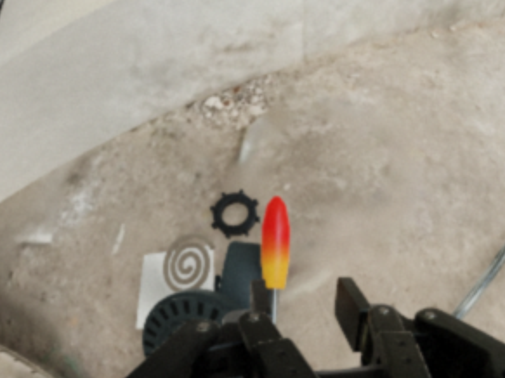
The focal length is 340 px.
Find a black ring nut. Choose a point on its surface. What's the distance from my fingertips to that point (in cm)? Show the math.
Where the fingertips would meet: at (300, 294), depth ≈ 17.1 cm
Black ring nut: at (245, 229), depth ≈ 34.6 cm
Forward = object depth - fingertip depth = 34.6 - 17.1 = 17.5 cm
Right of the fingertips ≈ -3.4 cm
Down from the fingertips ≈ -3.5 cm
Total distance = √(forward² + right² + down²) = √(17.5² + (-3.4)² + (-3.5)²) = 18.2 cm
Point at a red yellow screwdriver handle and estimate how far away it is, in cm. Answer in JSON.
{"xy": [280, 240], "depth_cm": 27.6}
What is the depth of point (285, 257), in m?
0.277
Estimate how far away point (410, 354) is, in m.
0.089
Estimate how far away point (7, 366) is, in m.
0.245
